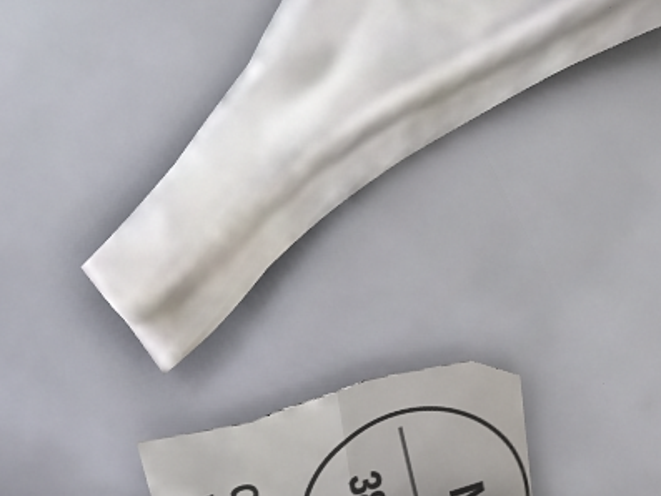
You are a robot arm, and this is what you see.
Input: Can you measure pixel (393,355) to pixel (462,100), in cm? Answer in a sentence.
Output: Pixel (462,100) lies at a distance from pixel (393,355) of about 5.3 cm.
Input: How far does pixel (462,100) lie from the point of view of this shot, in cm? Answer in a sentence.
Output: From the lens, pixel (462,100) is about 10.5 cm away.
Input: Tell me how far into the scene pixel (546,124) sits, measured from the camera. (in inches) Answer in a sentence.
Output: The z-distance from the camera to pixel (546,124) is 4.6 in.
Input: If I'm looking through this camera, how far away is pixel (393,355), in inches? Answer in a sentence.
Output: In this image, the depth of pixel (393,355) is roughly 4.2 in.
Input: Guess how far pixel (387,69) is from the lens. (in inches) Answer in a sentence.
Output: In this image, the depth of pixel (387,69) is roughly 3.8 in.
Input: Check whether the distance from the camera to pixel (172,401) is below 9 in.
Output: yes
